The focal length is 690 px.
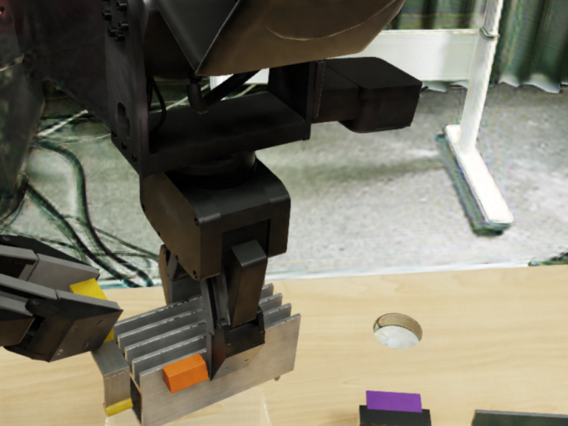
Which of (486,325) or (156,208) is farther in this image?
(486,325)

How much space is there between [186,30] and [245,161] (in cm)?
10.6

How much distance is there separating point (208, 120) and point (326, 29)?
0.12m

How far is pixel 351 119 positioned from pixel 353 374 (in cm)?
33.7

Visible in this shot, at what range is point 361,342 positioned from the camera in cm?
68.6

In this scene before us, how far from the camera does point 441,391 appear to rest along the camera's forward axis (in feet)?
2.10

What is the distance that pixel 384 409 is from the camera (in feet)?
1.80

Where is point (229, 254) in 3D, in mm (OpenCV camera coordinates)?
(-28, 21, 361)

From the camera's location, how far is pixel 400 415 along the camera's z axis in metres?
0.55

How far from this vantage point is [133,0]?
28.6cm

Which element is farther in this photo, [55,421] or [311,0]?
[55,421]

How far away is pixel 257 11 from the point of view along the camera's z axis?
0.22 metres

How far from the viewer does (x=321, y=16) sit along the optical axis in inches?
9.33

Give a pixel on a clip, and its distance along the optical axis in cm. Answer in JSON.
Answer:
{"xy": [117, 377], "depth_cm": 36.1}

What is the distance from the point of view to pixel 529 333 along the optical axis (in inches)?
27.53

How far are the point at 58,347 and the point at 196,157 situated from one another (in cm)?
11.2

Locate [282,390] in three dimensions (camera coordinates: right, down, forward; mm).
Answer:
(-1, 164, 636)

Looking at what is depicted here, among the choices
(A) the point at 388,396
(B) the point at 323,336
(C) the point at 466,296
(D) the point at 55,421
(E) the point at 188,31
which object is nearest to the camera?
(E) the point at 188,31
